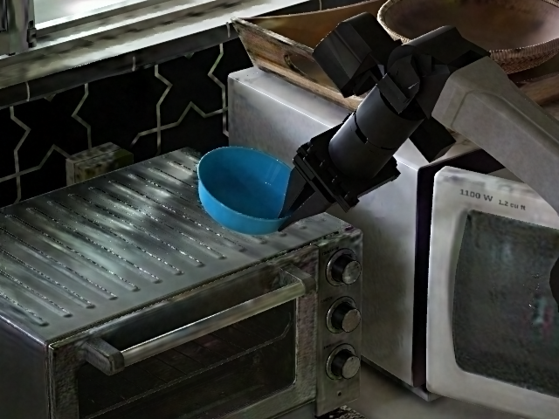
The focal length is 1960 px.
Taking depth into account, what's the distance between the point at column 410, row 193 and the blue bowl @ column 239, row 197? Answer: 0.26 meters.
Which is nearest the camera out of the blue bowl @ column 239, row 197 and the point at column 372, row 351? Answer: The blue bowl @ column 239, row 197.
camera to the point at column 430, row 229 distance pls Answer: 2.24 meters.
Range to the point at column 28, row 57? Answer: 2.42 meters.
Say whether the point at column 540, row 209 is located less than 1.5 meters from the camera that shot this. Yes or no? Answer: No.
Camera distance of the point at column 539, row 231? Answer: 2.14 meters.
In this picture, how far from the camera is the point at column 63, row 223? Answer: 2.18 meters.
